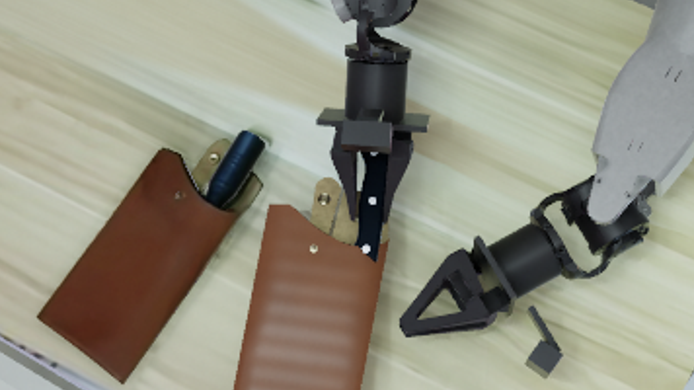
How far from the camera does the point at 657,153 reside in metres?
1.16

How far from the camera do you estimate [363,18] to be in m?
1.13

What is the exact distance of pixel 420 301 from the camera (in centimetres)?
117.2

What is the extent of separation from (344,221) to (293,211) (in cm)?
5.0

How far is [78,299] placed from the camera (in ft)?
4.25

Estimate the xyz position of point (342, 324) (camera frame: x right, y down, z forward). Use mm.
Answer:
(-5, 122, 1193)

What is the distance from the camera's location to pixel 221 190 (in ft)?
4.24

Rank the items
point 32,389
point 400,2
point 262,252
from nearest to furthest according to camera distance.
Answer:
point 32,389 < point 400,2 < point 262,252

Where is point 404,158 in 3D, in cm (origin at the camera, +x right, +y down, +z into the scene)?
(5.3, -3.3, 116.7)

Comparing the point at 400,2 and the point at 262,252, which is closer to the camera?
the point at 400,2

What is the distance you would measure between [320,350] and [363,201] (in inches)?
5.83

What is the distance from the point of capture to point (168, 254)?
4.227 feet

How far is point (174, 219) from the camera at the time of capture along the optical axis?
1291 mm

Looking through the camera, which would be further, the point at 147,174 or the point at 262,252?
the point at 147,174

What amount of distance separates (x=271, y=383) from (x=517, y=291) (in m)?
0.24

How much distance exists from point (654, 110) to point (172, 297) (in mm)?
507

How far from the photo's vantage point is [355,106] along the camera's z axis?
1.17 m
